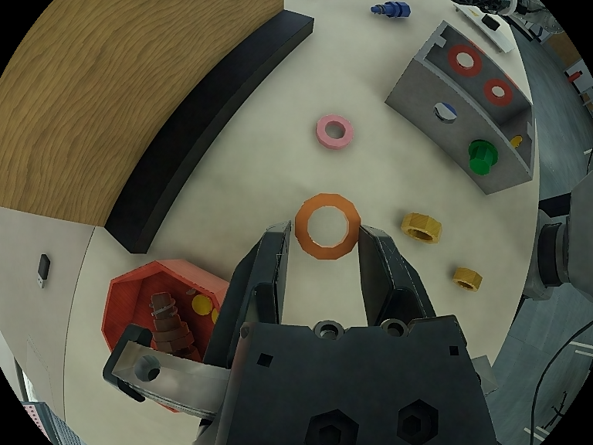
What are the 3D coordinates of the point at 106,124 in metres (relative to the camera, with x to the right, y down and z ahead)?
(-0.105, -0.054, 0.086)

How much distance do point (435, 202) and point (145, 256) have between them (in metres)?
0.225

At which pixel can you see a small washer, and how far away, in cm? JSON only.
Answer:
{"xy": [328, 141], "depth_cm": 15.0}

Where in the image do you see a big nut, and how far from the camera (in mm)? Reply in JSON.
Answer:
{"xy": [416, 227], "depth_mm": 128}

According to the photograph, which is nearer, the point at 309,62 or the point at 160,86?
the point at 160,86

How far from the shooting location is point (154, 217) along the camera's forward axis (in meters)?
0.131

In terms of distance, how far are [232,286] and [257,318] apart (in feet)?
0.040

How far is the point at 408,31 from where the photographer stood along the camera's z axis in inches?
7.25

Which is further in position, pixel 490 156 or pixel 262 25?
pixel 262 25

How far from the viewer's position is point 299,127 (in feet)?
0.517

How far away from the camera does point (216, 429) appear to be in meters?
0.021

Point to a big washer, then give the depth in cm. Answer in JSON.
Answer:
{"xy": [327, 200], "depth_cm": 10.4}

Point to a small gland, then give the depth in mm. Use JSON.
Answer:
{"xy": [396, 6], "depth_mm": 165}

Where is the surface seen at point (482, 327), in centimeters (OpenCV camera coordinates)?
(17.2, 9.7, 14.4)

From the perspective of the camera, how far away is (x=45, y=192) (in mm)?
64

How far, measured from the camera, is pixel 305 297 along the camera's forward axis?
0.143 m

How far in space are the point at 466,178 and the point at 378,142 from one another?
0.091 metres

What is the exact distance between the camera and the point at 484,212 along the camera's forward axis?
0.517 feet

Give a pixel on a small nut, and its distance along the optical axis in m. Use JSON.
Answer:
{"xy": [462, 279], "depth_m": 0.131}

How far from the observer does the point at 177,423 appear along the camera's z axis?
0.122 m

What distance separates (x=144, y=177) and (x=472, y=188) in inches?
10.30

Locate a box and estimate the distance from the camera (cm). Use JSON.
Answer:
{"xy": [429, 103], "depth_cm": 13.2}

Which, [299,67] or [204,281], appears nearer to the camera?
[204,281]
